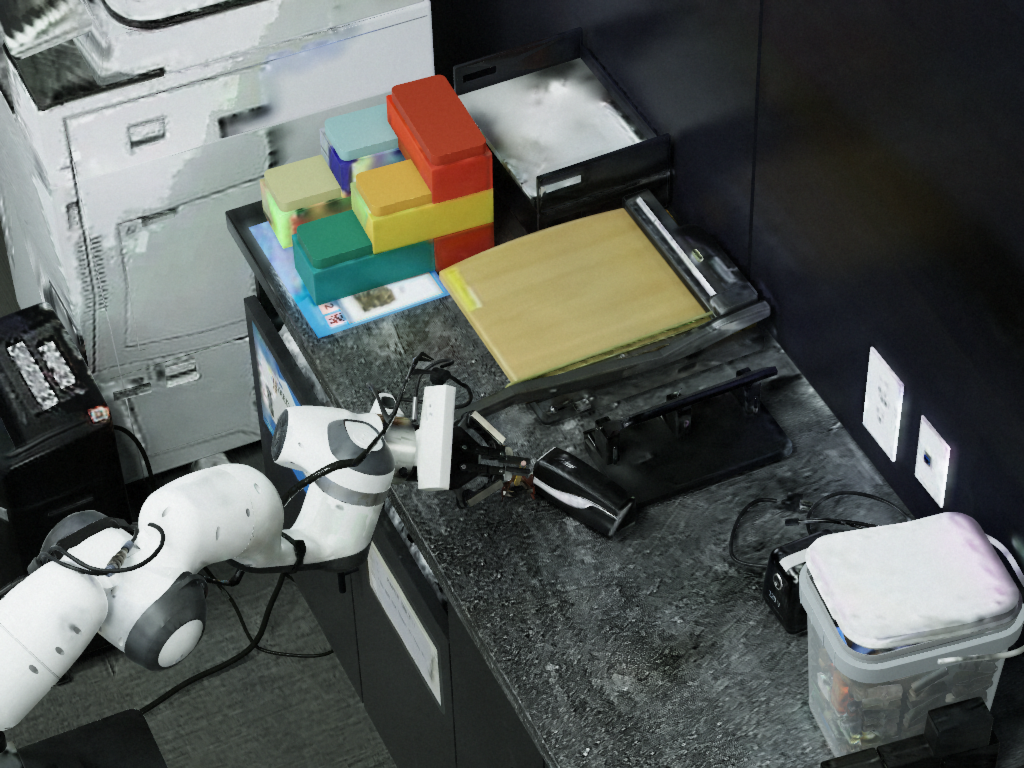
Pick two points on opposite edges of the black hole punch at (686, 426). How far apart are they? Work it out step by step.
True size ≈ 13.9 cm
Opposite edges: (674, 392), (707, 483)
Size in pixels = sqrt((707 - 674)^2 + (483 - 392)^2) = 97 px
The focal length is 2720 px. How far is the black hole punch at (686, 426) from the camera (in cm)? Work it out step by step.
Distance = focal length * true size / size in pixels = 2720 * 13.9 / 97 = 389.8 cm
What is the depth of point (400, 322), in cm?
401.9
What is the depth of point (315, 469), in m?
3.40
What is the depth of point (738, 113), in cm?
384.0
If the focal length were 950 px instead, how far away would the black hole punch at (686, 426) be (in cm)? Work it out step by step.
Distance = focal length * true size / size in pixels = 950 * 13.9 / 97 = 136.1 cm
